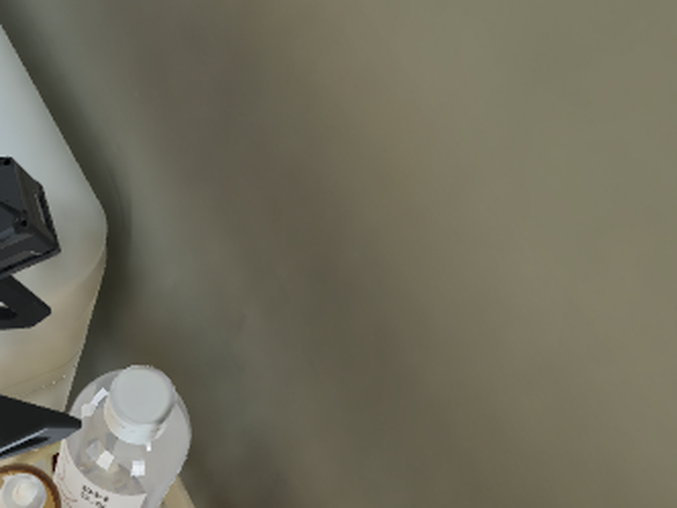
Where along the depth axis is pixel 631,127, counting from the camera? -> Around 29 cm.
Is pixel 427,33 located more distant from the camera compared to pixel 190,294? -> No.
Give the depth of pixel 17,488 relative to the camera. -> Around 48 cm.
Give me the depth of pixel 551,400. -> Around 35 cm.
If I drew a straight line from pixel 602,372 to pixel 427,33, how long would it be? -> Around 12 cm.
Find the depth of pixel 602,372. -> Around 33 cm.
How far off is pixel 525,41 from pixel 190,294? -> Around 31 cm.
